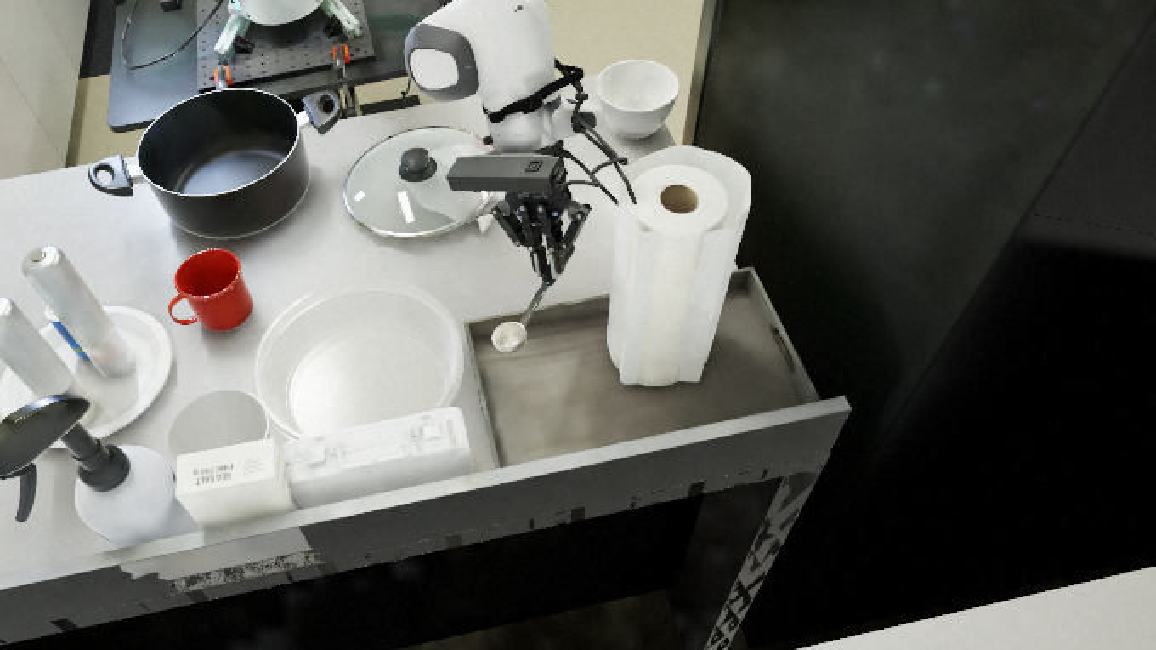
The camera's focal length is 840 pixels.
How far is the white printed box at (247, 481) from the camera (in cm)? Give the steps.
Real size ~ 11.2 cm
Edge pixels: (175, 496), (287, 473)
Size in pixels = sqrt((287 - 175)**2 + (496 - 473)**2) = 114 px
Depth = focal length * real size / size in pixels = 840 * 11.2 / 114 = 82.5 cm
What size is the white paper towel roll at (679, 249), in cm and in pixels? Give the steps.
Real size ~ 29.7 cm
Edge pixels: (668, 384), (689, 146)
Size in pixels = sqrt((689 - 668)**2 + (384 - 146)**2) = 239 px
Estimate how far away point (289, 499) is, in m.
0.90
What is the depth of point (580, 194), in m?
1.30
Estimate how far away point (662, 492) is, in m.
1.01
